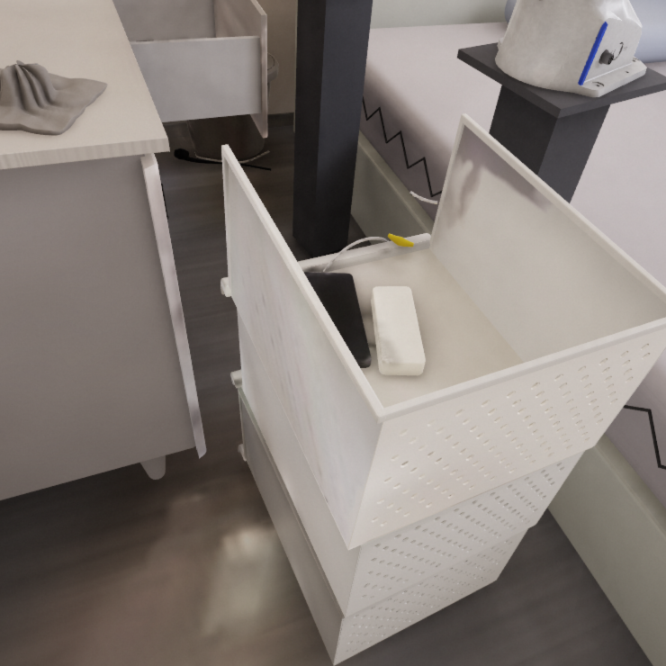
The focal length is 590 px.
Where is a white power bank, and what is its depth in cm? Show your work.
Location: (395, 331)
Opposite edges: (374, 333), (419, 328)
Apparent span = sqrt((419 - 374)^2 + (333 - 328)^2) = 45 px
Physical span: about 5.8 cm
Depth = focal length * physical span / apparent span = 590 * 5.8 / 45 = 76.0 cm
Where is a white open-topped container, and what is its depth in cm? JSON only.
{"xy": [536, 269], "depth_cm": 71.8}
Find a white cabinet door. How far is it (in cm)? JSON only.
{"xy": [153, 184], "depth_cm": 66.4}
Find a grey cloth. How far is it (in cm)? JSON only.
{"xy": [24, 91], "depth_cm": 62.3}
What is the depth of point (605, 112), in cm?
87.3
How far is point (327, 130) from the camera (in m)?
1.382
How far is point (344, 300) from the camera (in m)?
0.814
